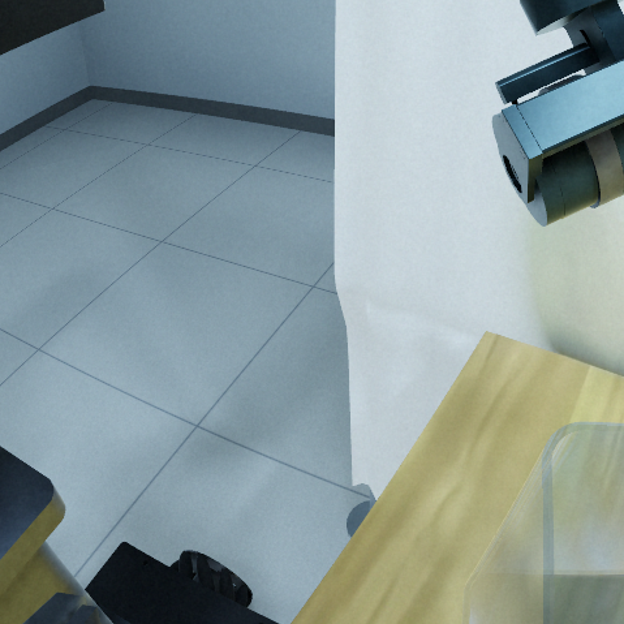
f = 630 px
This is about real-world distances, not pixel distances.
The vector from the spot at column 115, row 586 to the spot at column 569, row 205 has a length of 0.92 m.
The camera's distance to the spot at column 69, row 308 is greater than its distance to the spot at column 240, row 529 by 0.60 m.
The distance from the camera to the spot at column 569, row 205 is 0.27 m.
Comparing the spot at column 305, row 575 and the spot at column 115, row 586, the more distant object is the spot at column 305, row 575.
